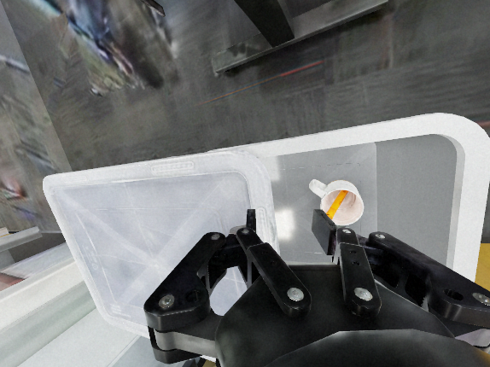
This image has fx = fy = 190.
Lateral offset, tool tip to the surface at <139, 224>? left: 25.7cm
From the fingertips, how far forward (along the gripper axis) is the surface at <139, 224>? 19.5cm
Is the surface at <473, 145> inside 26cm of the manipulator's finger tips? yes
Are my fingertips within 40cm of the surface at <472, 194>? yes
